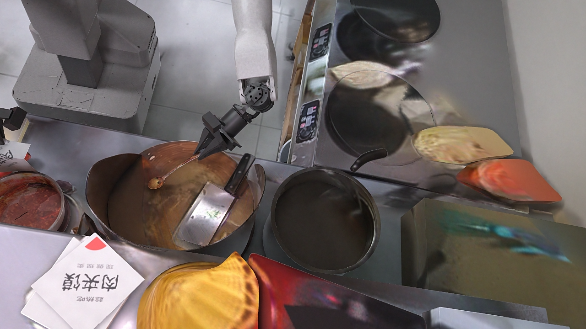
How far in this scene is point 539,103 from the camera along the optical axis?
155.8 cm

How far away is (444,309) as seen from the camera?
75.4 centimetres

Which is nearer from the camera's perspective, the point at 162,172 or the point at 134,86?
the point at 162,172

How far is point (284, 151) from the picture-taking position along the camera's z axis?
6.101 feet

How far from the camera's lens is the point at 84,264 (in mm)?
713

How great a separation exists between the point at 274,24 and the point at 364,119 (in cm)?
142.6

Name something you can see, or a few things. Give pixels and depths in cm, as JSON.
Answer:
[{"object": "white paper bag", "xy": [95, 278], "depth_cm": 70.7}, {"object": "long-handled metal spoon", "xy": [155, 183], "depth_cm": 105.4}]

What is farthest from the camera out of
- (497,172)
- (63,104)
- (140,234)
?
(63,104)

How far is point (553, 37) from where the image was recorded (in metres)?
1.55

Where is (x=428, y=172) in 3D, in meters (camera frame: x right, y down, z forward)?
(0.422, 0.026, 1.345)

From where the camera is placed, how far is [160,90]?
7.235 feet

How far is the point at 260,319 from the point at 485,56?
140.9 cm

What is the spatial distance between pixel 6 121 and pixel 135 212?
0.33 meters

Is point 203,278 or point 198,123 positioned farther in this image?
point 198,123

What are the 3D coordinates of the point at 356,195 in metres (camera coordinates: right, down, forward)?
(0.163, 0.081, 1.113)

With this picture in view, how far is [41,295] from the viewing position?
2.229 ft

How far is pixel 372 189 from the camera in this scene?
4.230 ft

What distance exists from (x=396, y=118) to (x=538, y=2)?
0.83 meters
